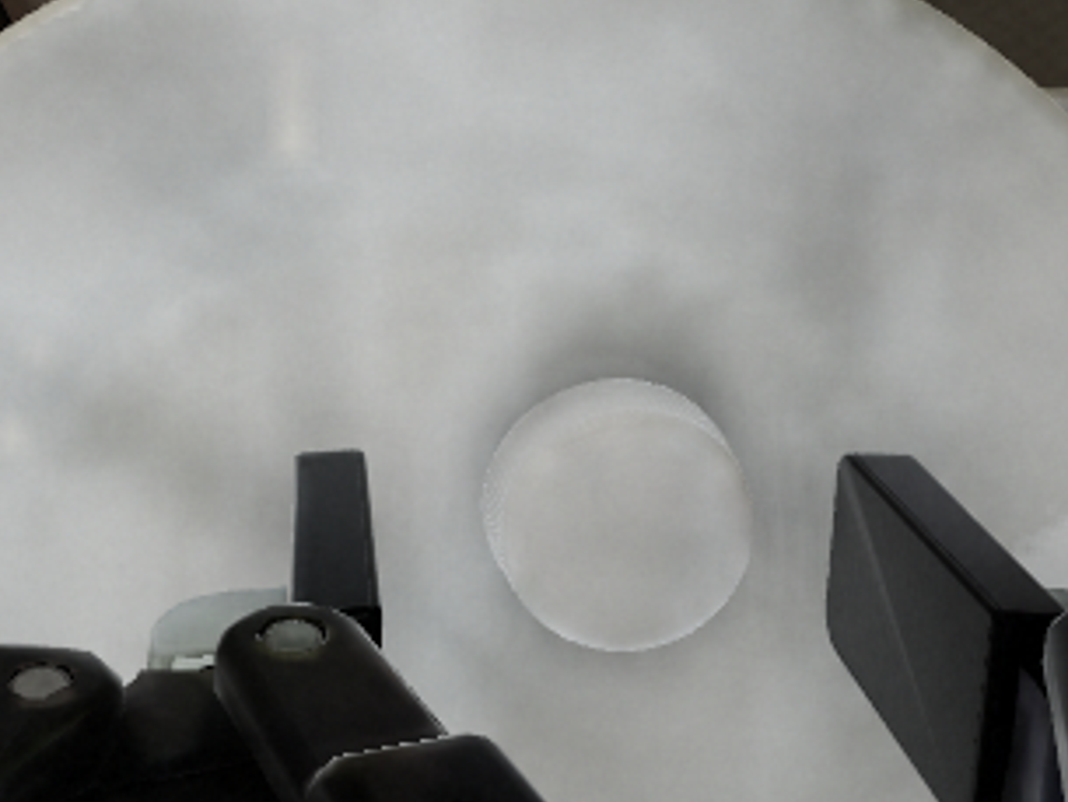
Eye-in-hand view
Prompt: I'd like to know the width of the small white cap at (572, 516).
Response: Maybe 2.7 centimeters.

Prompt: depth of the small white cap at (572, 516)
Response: I'd estimate 16.9 centimeters.

